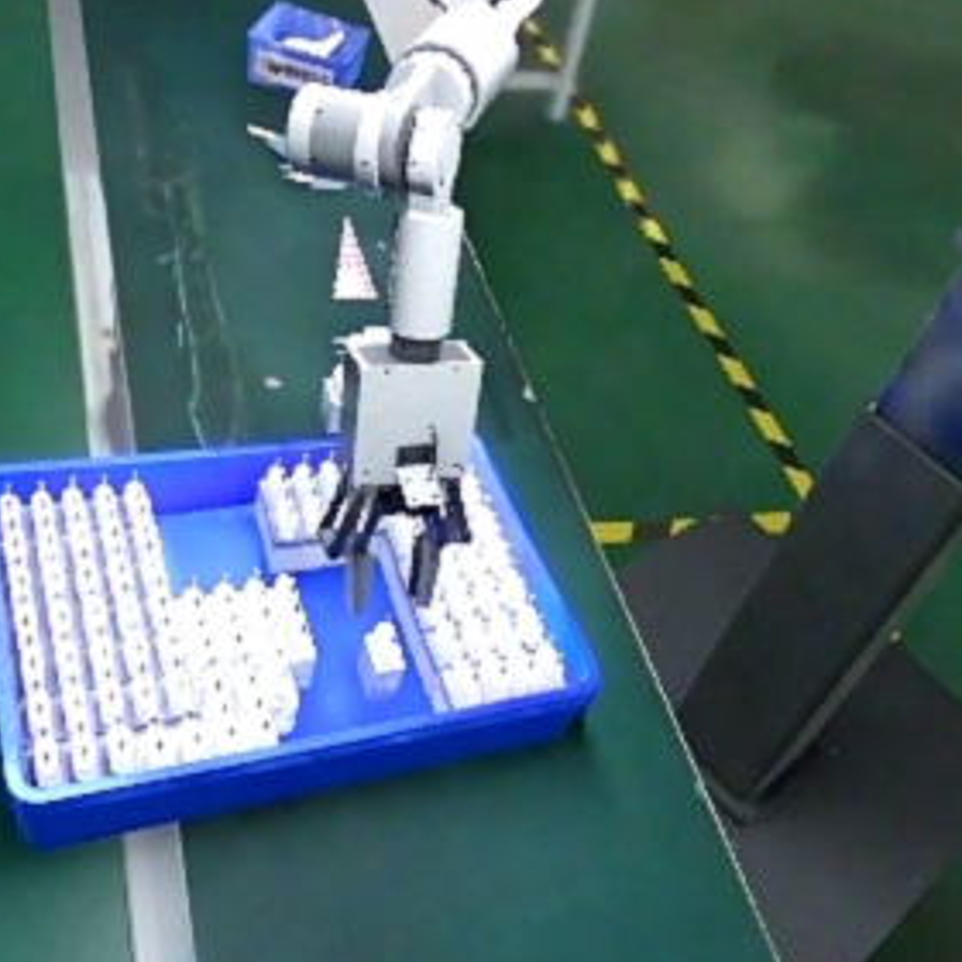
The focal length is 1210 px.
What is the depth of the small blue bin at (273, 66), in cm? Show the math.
True size: about 15.9 cm
Edges: (247, 34), (360, 71)
Size in the image = sqrt((360 - 247)^2 + (71 - 34)^2) = 119 px
Depth = focal length * true size / size in the image = 1210 * 15.9 / 119 = 161.7 cm
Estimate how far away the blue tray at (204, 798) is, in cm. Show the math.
True size: about 43.0 cm
Edges: (17, 833), (566, 723)
Size in the image = sqrt((566 - 17)^2 + (833 - 723)^2) = 560 px
Depth = focal length * true size / size in the image = 1210 * 43.0 / 560 = 92.9 cm
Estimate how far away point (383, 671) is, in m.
0.971
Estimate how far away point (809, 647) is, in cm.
130.6
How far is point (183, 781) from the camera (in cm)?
85.4
